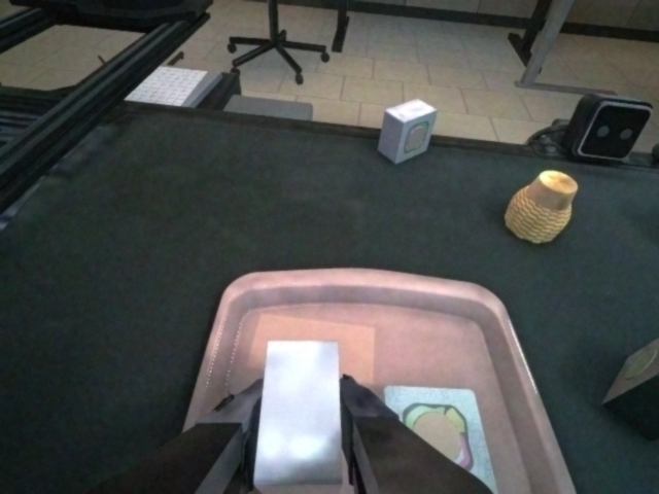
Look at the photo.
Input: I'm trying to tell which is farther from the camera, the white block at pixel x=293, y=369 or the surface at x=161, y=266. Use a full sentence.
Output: Of the white block at pixel x=293, y=369 and the surface at x=161, y=266, the more distant from the viewpoint is the surface at x=161, y=266.
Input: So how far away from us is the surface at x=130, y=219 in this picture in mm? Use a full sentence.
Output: As far as I can tell, the surface at x=130, y=219 is 232 mm from the camera.
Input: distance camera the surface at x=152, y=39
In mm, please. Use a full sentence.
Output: Seen from the camera, the surface at x=152, y=39 lies at a depth of 391 mm.
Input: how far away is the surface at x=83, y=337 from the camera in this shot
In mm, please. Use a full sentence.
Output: As far as I can tell, the surface at x=83, y=337 is 177 mm from the camera.
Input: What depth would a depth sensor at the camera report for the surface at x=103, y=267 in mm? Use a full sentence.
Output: The distance from the camera to the surface at x=103, y=267 is 206 mm.
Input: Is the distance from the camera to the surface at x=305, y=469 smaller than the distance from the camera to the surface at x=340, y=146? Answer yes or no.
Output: Yes
